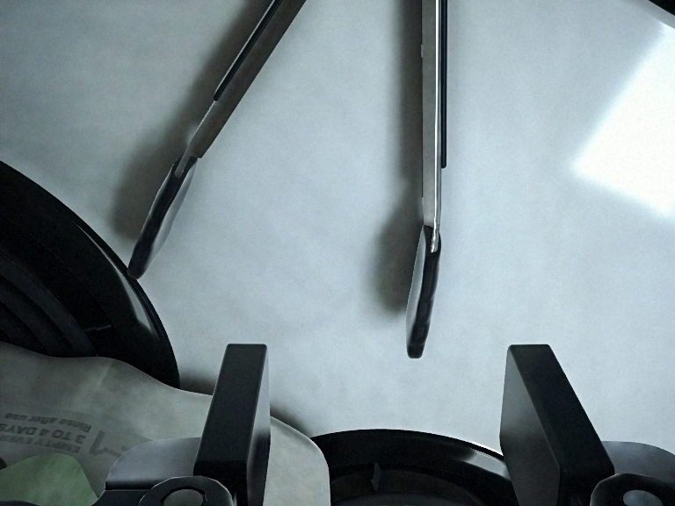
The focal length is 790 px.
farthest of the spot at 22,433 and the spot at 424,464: spot at 424,464
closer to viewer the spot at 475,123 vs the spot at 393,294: spot at 475,123
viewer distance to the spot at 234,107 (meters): 0.252
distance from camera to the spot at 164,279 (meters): 0.319
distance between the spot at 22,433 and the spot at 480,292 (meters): 0.178
